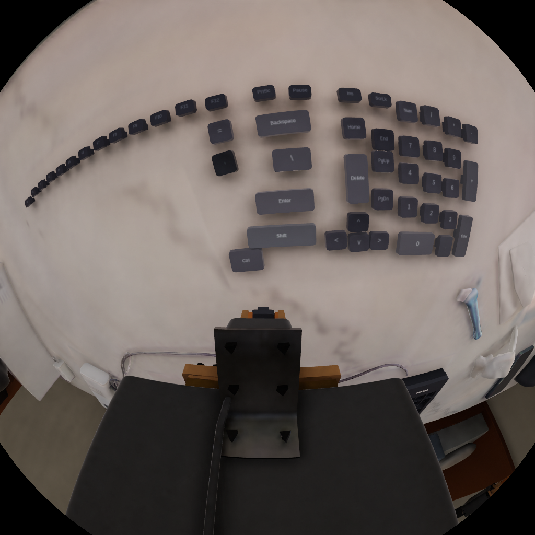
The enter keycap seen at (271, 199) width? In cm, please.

1.6 cm

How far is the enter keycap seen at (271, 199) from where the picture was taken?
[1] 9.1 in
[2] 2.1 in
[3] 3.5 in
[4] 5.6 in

4

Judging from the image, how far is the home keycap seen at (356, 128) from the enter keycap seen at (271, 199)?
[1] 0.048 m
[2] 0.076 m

2

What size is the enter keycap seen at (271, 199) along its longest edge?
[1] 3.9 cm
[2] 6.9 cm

1

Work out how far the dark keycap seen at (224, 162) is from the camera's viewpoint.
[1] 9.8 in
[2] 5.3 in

2

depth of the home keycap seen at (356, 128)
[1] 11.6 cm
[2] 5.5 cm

1

